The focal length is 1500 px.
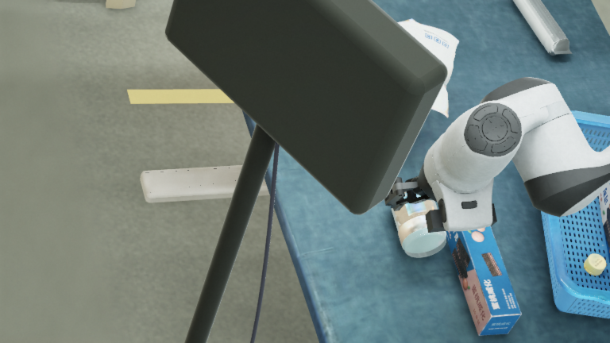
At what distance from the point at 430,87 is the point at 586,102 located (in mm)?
1556

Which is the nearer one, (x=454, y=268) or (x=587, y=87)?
(x=454, y=268)

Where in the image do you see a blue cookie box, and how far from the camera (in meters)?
(490, 290), 2.145 meters

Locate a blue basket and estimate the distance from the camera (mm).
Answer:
[574,294], 2118 mm

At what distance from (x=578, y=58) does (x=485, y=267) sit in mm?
573

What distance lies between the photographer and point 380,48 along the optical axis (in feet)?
3.333

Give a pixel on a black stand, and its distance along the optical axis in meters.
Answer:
(310,60), 1.062 meters

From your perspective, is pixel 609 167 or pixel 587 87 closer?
pixel 609 167

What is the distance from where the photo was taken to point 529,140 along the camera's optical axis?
6.241ft

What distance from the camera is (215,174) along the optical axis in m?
3.167

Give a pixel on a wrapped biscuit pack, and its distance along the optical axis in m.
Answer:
[537,20], 2.570 m

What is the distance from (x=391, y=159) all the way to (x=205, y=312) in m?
0.352

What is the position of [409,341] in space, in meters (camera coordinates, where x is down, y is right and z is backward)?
(0.241, 0.148, -2.118)

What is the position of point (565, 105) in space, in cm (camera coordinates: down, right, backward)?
(-8.4, 33.6, -192.8)

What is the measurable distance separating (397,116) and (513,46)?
1570mm

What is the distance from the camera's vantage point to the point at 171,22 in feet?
3.791

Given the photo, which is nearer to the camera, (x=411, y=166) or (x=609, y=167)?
(x=609, y=167)

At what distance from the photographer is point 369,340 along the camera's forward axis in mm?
2101

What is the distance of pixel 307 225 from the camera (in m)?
2.200

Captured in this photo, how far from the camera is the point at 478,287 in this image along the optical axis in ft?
7.059

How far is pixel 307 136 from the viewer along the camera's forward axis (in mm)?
1104
